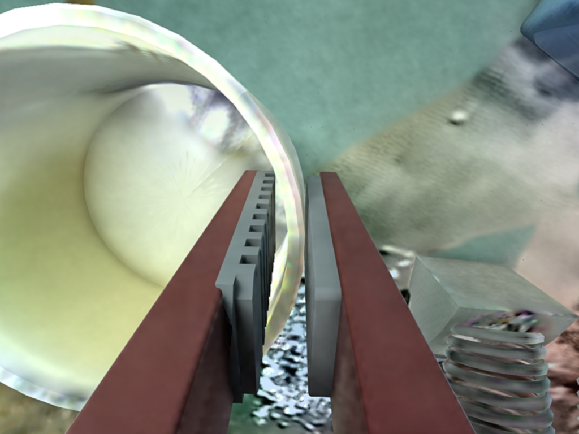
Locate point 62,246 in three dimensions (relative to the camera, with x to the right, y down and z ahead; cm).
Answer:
(-6.5, 0.8, 9.2)

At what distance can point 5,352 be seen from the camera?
67mm

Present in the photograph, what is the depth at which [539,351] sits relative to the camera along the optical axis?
11.0 centimetres

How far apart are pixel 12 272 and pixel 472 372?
14.2cm

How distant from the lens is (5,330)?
0.228 ft

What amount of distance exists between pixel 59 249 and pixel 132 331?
3.2 cm

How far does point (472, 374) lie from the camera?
11.3cm

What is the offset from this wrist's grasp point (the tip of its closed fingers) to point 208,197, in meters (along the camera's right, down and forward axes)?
(-0.025, -0.005, 0.023)

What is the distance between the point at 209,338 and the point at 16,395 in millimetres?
121

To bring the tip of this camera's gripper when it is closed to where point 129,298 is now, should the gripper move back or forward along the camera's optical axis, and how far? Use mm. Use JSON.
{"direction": "forward", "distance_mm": 22}

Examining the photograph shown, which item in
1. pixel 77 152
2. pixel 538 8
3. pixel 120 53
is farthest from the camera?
pixel 538 8

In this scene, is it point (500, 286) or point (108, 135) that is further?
point (500, 286)

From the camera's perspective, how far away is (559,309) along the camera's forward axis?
12.3cm

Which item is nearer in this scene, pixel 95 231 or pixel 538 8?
pixel 95 231

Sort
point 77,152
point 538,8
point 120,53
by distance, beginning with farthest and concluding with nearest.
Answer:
point 538,8, point 77,152, point 120,53

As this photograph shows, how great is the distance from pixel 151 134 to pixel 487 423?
0.546 feet

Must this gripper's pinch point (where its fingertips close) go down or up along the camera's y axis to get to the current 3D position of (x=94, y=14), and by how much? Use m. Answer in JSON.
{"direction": "up", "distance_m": 0.029}

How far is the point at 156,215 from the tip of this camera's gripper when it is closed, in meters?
0.048

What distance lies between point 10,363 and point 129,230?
4.5 cm

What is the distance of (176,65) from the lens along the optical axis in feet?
0.222

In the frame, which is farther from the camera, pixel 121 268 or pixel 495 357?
pixel 495 357

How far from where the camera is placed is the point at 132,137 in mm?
96

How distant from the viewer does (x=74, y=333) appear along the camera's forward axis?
79 mm

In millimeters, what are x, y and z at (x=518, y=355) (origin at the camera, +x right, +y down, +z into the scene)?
(77, 46, 108)

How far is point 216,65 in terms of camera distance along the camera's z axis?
0.051 m

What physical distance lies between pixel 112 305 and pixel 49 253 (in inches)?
0.85

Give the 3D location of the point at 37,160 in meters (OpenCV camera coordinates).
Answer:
(-0.065, -0.015, 0.083)
